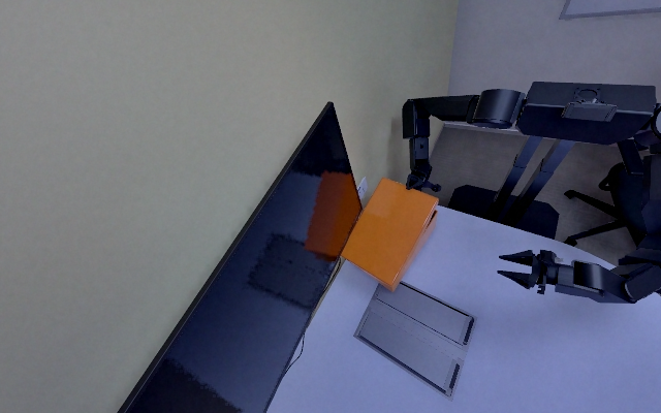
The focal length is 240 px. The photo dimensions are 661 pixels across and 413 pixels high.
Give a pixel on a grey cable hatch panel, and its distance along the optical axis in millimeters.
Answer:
[448, 347], 906 millimeters

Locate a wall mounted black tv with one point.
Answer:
(291, 243)

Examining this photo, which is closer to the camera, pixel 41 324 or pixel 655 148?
pixel 41 324

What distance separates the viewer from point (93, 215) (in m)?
0.361

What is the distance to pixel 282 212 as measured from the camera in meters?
0.524

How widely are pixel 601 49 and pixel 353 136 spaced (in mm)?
1805

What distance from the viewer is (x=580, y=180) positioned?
70.42 inches

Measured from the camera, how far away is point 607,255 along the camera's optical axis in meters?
1.502

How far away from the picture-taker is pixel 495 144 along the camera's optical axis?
2.167m

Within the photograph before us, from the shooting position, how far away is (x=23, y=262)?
12.44 inches

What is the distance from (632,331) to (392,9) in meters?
1.421

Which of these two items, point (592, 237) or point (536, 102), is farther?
point (592, 237)

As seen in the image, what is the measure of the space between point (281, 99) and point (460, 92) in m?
2.103

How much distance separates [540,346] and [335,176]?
0.946 m

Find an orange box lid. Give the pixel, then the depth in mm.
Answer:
(387,222), 981 mm

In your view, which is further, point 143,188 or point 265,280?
point 265,280

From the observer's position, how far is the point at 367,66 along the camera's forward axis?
0.886 meters

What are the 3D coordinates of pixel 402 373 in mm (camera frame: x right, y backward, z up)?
(275, -906, -639)

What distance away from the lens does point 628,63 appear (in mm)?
1461

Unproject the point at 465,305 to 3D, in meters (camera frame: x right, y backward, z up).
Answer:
(0.550, -0.966, -0.403)
